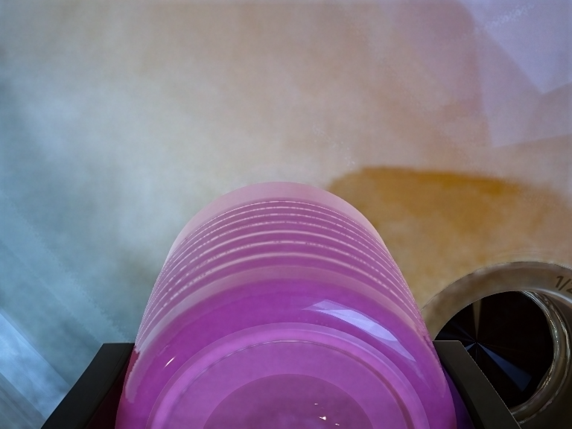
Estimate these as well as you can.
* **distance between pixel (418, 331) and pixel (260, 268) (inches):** 1.1
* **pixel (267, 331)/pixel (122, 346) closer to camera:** pixel (267, 331)
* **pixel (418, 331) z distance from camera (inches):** 3.4
